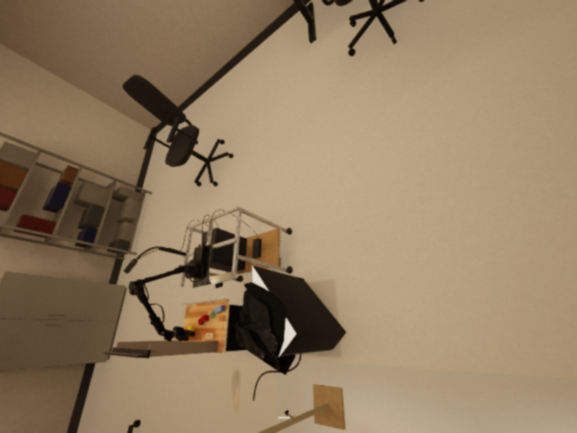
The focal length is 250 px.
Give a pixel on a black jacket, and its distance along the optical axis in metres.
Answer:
(268, 346), 1.129 metres

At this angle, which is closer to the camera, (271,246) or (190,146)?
(271,246)

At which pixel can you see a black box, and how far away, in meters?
[303, 311], 1.336 meters

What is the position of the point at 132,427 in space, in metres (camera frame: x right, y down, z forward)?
(-1.404, 1.903, 2.287)

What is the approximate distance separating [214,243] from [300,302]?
0.74 meters

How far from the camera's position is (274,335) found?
3.771 feet

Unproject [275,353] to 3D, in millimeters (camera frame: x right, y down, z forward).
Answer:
(-58, 606, 1125)

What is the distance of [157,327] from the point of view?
127.1 cm

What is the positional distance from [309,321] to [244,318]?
1.069 ft

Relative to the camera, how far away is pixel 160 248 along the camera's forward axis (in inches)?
63.13

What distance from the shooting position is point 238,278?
2.10 metres

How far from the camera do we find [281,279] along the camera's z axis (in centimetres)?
151.9

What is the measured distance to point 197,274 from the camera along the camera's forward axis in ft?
4.80

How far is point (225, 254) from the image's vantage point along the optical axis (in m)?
1.80

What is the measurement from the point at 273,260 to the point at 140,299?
2.705 feet

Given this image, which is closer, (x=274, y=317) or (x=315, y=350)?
(x=274, y=317)

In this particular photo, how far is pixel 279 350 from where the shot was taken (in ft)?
3.69

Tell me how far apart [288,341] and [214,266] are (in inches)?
35.10

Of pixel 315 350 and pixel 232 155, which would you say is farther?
pixel 232 155
